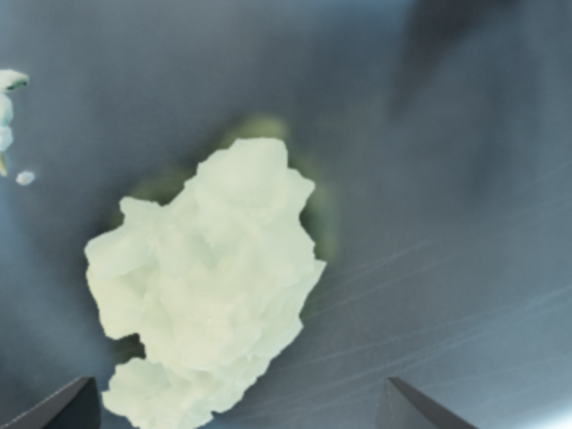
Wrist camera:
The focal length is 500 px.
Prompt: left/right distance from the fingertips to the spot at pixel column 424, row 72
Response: right by 0.047 m

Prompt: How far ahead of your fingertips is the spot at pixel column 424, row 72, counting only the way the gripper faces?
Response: 0.038 m

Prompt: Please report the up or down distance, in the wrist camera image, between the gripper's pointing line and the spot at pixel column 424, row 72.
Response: up by 0.071 m

